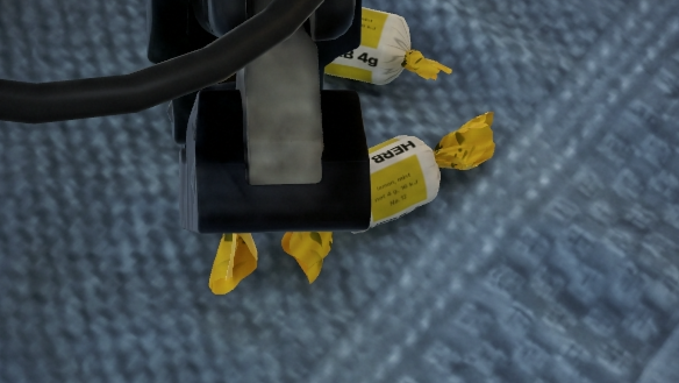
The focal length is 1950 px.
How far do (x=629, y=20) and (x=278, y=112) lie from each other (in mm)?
183

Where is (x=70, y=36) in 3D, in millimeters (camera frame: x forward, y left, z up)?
(442, 61, 35)

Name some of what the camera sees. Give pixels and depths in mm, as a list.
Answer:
- yellow candy (224, 272): 392 mm

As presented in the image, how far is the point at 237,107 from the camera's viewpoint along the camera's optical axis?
0.970 ft

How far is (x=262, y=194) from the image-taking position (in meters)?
0.290

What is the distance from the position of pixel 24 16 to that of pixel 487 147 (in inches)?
4.35

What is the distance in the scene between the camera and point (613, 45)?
451 mm

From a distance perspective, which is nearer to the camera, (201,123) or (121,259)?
(201,123)

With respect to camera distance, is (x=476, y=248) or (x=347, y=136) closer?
(x=347, y=136)

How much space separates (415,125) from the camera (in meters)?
0.432

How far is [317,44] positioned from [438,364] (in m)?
0.099

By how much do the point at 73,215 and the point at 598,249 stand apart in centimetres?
11.3

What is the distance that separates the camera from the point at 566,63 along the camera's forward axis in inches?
17.60

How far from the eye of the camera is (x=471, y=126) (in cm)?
41.8

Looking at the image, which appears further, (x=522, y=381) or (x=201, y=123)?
(x=522, y=381)

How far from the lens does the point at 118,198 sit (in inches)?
16.53

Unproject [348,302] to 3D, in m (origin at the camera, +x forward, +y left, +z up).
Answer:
(0.414, -0.002, -0.023)

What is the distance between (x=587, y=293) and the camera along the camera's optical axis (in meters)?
0.418
